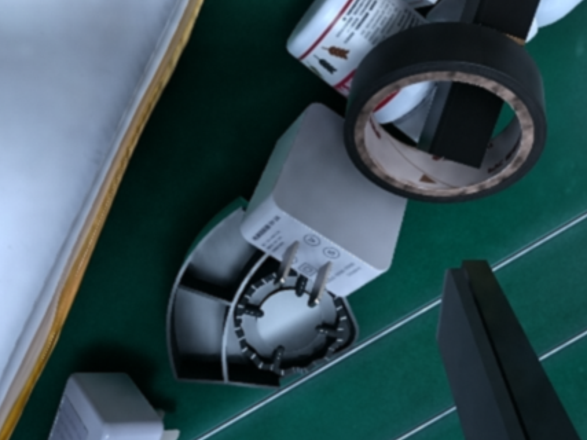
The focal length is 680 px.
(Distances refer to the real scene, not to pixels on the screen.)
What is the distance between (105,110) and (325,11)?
3.40 inches

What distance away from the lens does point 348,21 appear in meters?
0.21

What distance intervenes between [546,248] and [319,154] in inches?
4.39

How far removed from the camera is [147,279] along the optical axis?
0.845ft

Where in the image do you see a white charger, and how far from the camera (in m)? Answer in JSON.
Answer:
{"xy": [303, 201], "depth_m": 0.209}

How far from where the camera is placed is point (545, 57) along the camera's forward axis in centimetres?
25.6

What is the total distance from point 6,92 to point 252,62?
87 mm

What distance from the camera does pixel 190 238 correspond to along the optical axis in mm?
256

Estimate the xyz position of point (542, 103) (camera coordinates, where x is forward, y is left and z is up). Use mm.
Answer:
(193, -70, 33)

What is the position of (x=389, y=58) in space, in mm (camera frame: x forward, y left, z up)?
(194, -27, 46)

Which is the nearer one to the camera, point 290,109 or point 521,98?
point 521,98

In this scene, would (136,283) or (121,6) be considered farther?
(136,283)

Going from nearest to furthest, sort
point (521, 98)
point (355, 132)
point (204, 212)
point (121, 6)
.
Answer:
point (521, 98) → point (355, 132) → point (121, 6) → point (204, 212)

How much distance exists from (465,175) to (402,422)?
118mm

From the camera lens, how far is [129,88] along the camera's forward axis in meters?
0.24

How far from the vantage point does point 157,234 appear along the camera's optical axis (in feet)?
0.83

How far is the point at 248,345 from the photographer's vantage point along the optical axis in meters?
0.24

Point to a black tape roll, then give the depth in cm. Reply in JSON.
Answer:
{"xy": [521, 91], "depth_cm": 18.7}

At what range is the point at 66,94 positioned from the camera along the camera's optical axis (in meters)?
0.23
